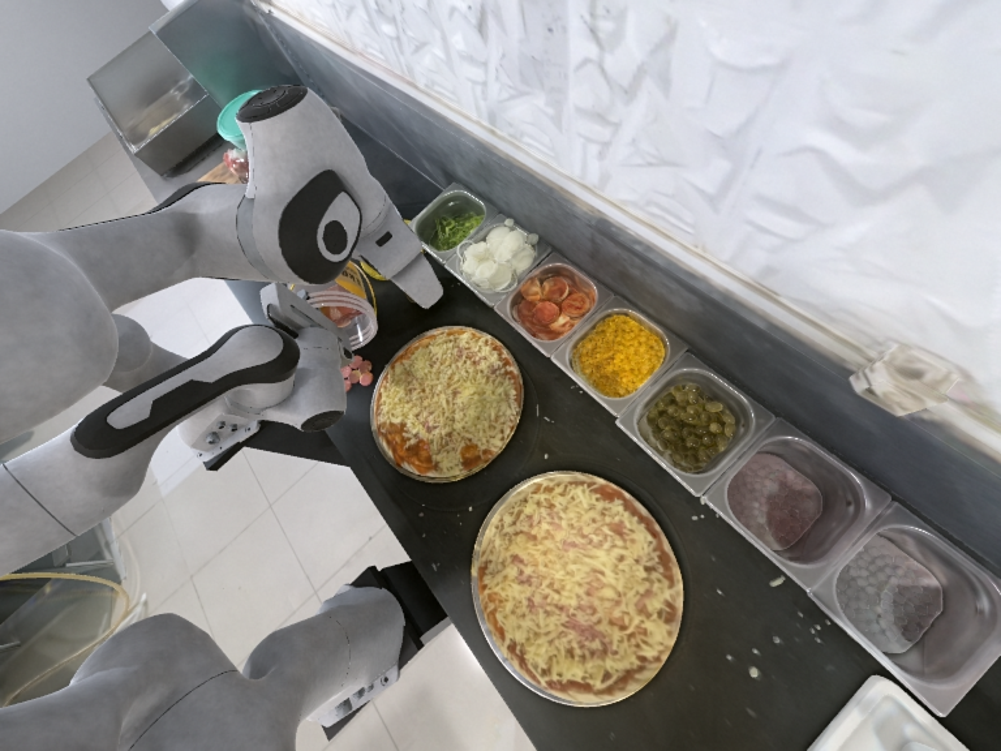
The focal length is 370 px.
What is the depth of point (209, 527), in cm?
179.3
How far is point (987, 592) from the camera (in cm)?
45.5
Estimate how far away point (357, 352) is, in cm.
90.7
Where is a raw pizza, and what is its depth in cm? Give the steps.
Position in the image: (609, 614)
Endpoints: (490, 633), (668, 544)
Size in the image = √((668 - 490)² + (633 - 544)²) = 199 px
Real size ≈ 33.7 cm
Distance = focal length · real size / size in the image = 370 · 33.7 / 199 = 62.7 cm
